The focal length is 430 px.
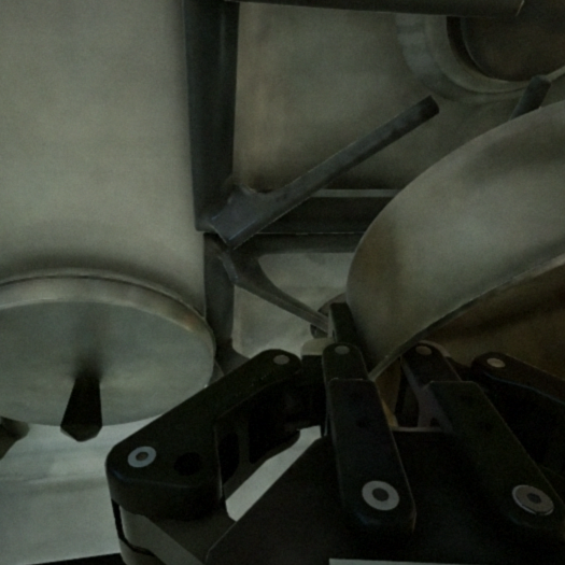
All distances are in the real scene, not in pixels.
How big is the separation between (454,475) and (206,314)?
20.7cm

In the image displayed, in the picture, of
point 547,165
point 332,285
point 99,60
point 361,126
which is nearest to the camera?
point 547,165

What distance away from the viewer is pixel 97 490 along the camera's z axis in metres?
0.383

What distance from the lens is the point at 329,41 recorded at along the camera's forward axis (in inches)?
7.08

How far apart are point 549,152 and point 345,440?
91mm

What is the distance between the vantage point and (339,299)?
0.309 m

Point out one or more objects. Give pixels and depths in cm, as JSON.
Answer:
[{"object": "silver pot lid", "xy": [100, 365], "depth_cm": 25.1}, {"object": "burner grate", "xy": [300, 199], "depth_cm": 18.8}]

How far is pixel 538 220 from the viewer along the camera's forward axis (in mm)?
104

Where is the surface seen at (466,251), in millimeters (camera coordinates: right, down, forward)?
(48, -8, 113)

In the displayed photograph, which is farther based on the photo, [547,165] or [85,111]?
[85,111]

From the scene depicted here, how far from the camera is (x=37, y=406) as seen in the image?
0.916 ft

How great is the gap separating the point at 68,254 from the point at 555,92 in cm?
25.5

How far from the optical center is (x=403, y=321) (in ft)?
0.403

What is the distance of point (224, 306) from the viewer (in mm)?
270

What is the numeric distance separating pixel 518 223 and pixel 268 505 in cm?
8.6

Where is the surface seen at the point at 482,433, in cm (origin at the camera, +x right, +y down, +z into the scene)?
(4.0, 3.0, 8.7)

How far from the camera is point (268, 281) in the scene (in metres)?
0.242
